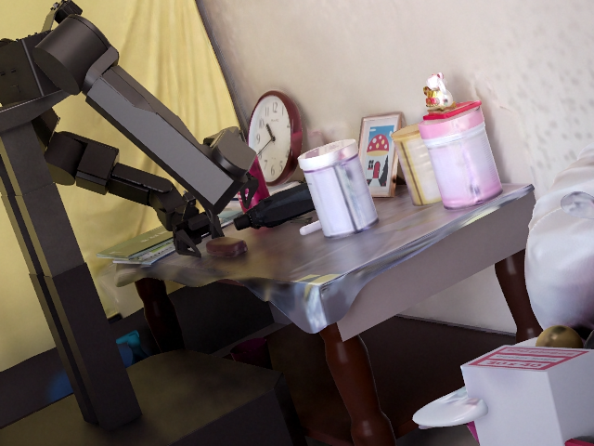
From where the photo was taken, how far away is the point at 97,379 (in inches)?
98.38

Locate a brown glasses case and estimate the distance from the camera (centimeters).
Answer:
(216,244), 277.4 centimeters

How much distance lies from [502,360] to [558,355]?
0.291 feet

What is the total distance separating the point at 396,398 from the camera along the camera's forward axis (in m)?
2.575

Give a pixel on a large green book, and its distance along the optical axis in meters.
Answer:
(135, 249), 2.989 meters

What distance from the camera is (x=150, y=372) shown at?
111.60 inches

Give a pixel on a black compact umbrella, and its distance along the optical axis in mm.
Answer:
(281,202), 2888 mm

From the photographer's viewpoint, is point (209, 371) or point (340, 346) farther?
point (209, 371)

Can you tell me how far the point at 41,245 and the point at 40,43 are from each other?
0.415m

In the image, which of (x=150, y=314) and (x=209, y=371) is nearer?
(x=209, y=371)

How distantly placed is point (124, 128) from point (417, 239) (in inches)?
23.92

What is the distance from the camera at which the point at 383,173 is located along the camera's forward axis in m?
2.835

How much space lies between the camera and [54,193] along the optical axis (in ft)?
8.025

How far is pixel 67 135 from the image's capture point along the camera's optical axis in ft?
9.729

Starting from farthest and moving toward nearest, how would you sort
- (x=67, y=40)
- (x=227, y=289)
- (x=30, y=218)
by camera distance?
(x=227, y=289) > (x=30, y=218) > (x=67, y=40)

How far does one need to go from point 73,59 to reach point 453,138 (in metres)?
0.772

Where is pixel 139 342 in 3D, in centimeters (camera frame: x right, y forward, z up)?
(-45.1, 344.9, -34.2)

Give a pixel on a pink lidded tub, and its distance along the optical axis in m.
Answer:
[465, 169], 2.459 m

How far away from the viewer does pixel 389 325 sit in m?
3.064

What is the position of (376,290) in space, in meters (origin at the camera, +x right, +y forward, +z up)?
(0.153, 2.325, -0.130)

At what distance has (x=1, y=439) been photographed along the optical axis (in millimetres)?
2696
